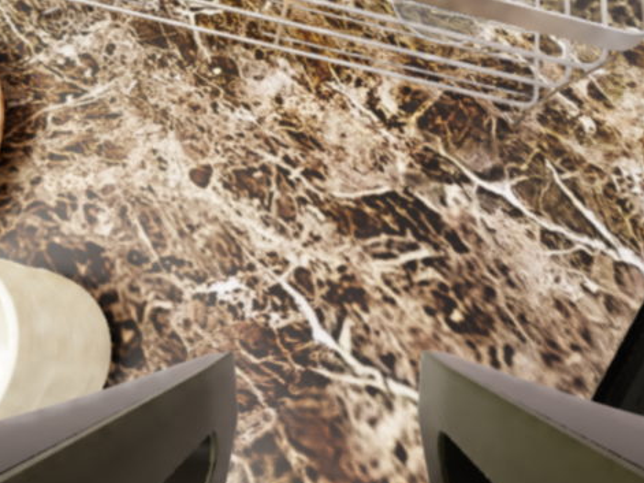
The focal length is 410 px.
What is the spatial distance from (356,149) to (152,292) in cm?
16.8

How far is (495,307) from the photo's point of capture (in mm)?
278

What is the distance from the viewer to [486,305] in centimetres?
27.7

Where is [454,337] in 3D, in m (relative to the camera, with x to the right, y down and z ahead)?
(0.087, 0.062, 0.268)

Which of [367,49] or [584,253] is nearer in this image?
[584,253]

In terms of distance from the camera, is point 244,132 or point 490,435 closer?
point 490,435

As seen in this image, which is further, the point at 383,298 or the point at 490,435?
the point at 383,298

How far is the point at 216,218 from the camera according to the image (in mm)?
272

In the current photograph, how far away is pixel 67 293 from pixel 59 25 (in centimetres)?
20.8

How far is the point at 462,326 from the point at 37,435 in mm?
269

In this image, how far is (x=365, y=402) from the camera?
25.0 centimetres

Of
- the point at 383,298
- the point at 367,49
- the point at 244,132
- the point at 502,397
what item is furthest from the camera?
the point at 367,49

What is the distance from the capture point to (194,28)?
279 millimetres

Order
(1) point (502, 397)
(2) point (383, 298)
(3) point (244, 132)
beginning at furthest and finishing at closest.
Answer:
(3) point (244, 132) → (2) point (383, 298) → (1) point (502, 397)

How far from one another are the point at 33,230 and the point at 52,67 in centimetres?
11.9

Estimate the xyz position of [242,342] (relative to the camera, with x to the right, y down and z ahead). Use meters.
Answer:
(-0.048, 0.061, 0.252)

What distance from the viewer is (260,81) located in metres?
0.306

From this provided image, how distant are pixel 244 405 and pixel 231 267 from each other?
3.27 inches

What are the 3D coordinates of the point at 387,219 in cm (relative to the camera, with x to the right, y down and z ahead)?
(4.6, -1.5, 28.7)

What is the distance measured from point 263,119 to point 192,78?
6.0 cm

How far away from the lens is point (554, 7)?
0.365m

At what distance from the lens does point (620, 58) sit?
35.7cm

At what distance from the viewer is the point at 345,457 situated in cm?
24.0
